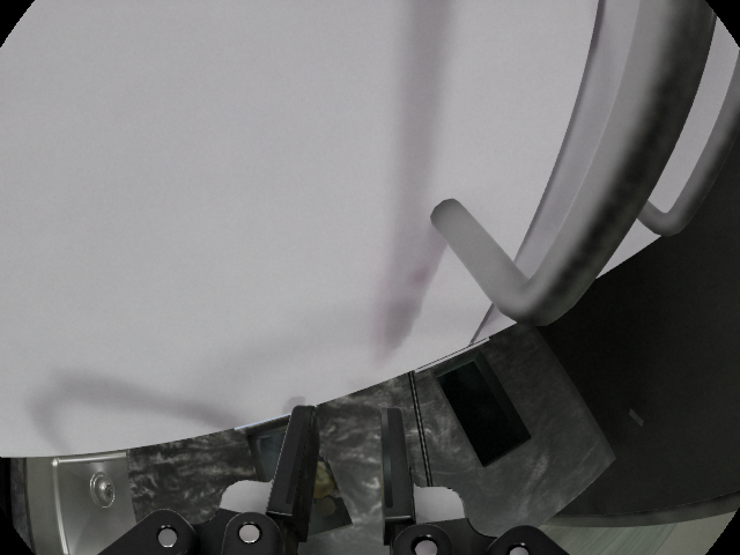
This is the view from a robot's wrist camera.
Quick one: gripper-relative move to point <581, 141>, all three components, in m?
right by 0.064, up by 0.087, forward by 0.008

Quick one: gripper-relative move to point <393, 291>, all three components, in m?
right by 0.013, up by 0.043, forward by 0.009

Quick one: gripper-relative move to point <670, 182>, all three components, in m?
right by 0.196, up by 0.089, forward by 0.066

